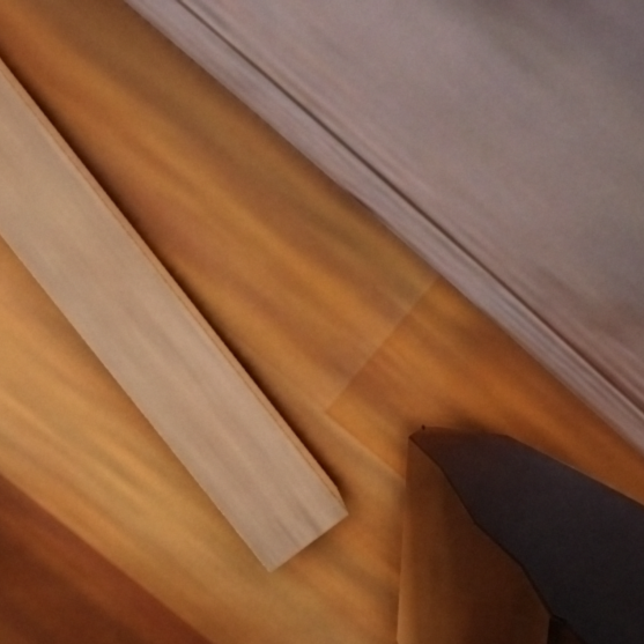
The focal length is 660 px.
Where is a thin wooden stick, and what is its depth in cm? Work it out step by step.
Pixel: (212, 428)
Edge pixels: (47, 293), (131, 226)
Span in pixels = sqrt((131 - 47)^2 + (293 - 226)^2) = 107 px
Physical span: about 1.1 cm
Distance from the camera = focal length * physical span / span in pixels = 660 * 1.1 / 107 = 6.8 cm
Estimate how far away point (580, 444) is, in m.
0.08
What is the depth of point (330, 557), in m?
0.08
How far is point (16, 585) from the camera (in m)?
0.08
